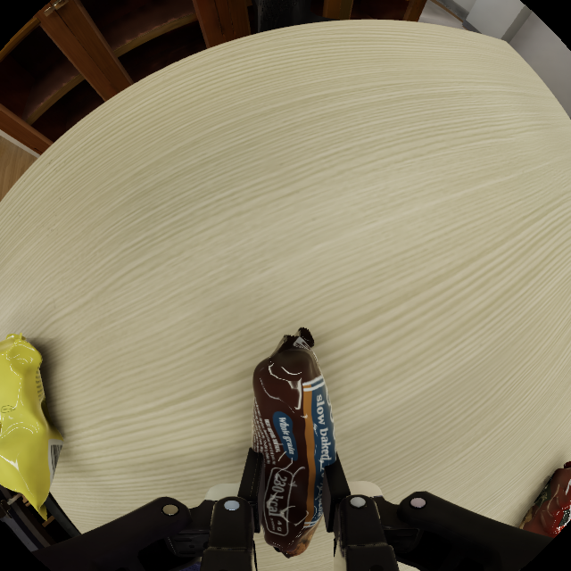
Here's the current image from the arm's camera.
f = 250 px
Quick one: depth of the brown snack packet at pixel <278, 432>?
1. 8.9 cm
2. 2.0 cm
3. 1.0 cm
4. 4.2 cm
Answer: 1
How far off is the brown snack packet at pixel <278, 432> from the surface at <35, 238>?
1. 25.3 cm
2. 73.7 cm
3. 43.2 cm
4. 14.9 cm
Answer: 1
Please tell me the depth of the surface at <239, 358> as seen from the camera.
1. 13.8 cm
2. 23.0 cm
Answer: 1
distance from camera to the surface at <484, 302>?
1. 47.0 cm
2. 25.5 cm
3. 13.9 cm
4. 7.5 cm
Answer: 3
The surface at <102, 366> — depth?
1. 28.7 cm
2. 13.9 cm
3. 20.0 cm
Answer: 2
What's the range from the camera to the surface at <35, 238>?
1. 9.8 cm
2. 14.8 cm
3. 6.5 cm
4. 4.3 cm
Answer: 2
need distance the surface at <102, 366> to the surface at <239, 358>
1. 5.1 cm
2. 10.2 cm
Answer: 2
